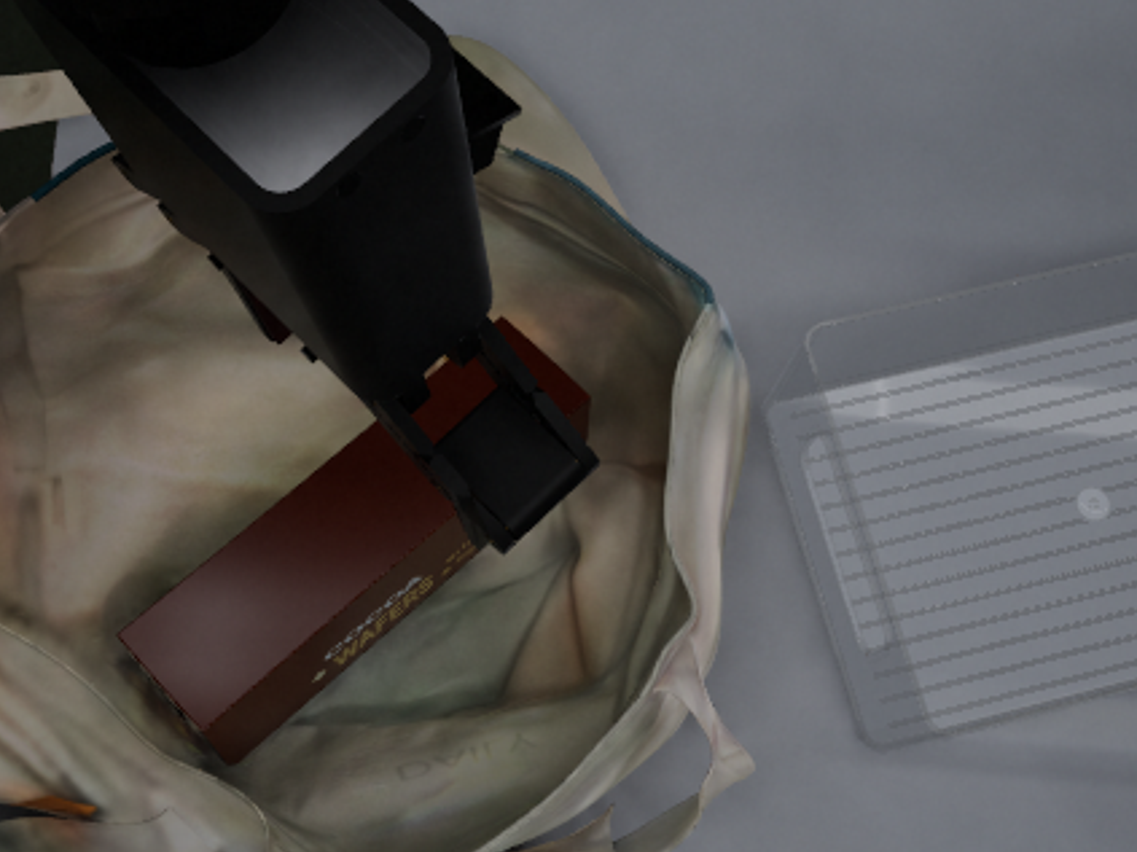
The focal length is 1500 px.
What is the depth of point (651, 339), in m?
0.575
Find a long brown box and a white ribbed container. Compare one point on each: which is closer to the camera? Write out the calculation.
Long brown box: at (275, 659), depth ≈ 50.3 cm
White ribbed container: at (1106, 520), depth ≈ 60.8 cm
Comparison: 50.3 < 60.8
Closer to the camera: long brown box
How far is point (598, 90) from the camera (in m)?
0.648
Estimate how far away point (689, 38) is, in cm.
65.7
